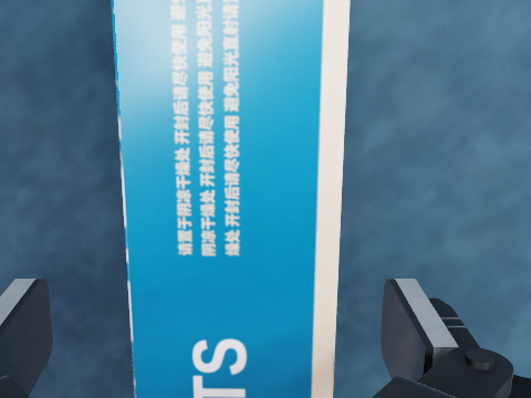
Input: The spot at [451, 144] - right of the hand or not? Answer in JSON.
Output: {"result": true}
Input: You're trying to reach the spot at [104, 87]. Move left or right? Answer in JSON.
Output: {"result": "left"}
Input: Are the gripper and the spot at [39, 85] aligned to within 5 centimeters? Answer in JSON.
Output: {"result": false}
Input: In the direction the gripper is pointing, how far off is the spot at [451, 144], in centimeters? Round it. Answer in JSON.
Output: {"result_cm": 7}
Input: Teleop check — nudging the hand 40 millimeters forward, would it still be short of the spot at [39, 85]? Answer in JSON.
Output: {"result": true}
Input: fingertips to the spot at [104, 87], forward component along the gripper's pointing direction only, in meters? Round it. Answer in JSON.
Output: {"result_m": 0.07}
